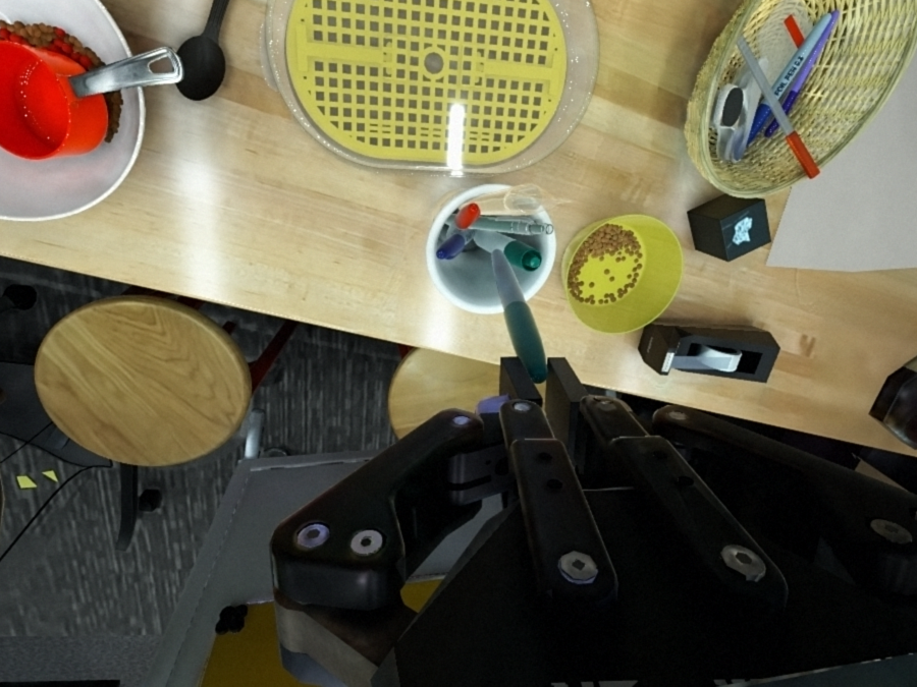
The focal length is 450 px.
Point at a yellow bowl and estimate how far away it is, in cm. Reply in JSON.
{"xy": [640, 300], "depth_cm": 46.9}
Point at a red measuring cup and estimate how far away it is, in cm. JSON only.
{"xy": [22, 84], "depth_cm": 32.2}
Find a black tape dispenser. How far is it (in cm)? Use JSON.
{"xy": [680, 345], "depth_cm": 47.3}
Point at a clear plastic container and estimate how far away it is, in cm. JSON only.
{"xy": [483, 90], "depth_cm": 33.1}
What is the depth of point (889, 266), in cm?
53.0
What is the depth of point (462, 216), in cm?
29.4
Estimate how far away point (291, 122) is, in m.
0.38
